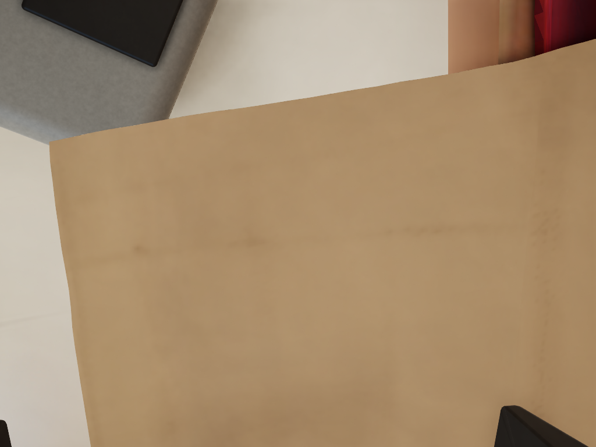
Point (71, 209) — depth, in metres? 0.115 metres
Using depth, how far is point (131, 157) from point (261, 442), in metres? 0.067 metres
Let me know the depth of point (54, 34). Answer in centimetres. 70.0 centimetres
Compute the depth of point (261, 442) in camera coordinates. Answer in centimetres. 13.8 centimetres
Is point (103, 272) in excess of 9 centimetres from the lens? yes
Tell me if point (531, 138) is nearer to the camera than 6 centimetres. no
